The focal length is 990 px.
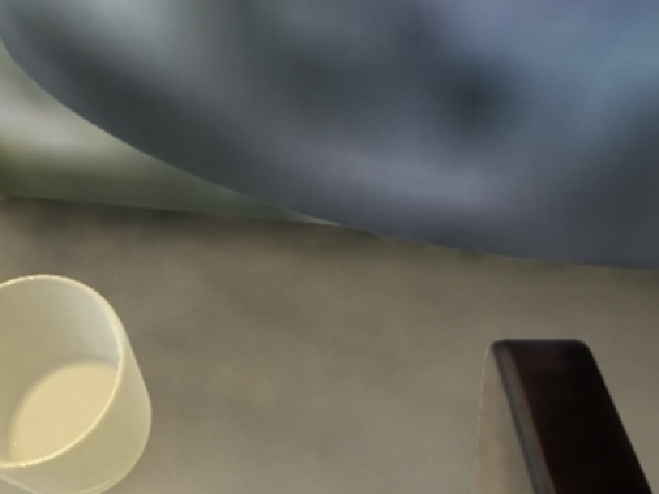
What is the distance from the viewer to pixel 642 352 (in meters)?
0.23

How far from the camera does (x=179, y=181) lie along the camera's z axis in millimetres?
212

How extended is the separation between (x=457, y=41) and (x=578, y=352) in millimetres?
55

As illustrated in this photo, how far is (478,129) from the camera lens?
126mm

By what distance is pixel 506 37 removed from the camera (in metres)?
0.11

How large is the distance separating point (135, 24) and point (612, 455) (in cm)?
9.5

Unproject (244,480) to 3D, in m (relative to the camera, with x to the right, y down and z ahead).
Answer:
(-0.018, 0.050, 0.220)

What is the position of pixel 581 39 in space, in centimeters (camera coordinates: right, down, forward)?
(2.8, -2.3, 11.0)

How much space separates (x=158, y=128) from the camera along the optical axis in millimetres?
153

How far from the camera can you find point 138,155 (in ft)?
0.67

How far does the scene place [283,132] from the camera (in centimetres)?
13.8

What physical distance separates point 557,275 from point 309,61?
0.428ft

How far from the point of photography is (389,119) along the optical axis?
129 millimetres

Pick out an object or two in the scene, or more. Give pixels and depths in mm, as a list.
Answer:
- small translucent cup (38,370): 228 mm
